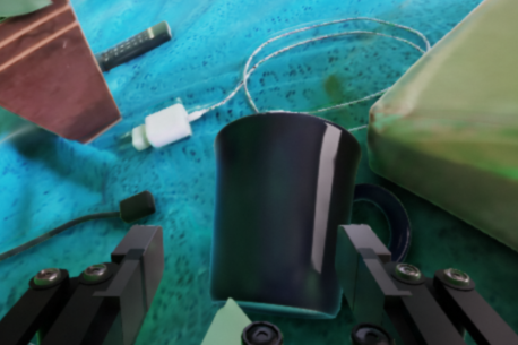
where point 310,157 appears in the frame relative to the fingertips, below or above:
Above.
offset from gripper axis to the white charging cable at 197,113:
0.05 m left, 0.01 m up.
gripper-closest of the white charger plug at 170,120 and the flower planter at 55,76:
The white charger plug.
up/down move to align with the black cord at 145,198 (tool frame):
0.06 m down.
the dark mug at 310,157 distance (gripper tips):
0.09 m.
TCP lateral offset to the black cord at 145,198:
0.09 m left.
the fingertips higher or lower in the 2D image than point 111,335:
Higher.
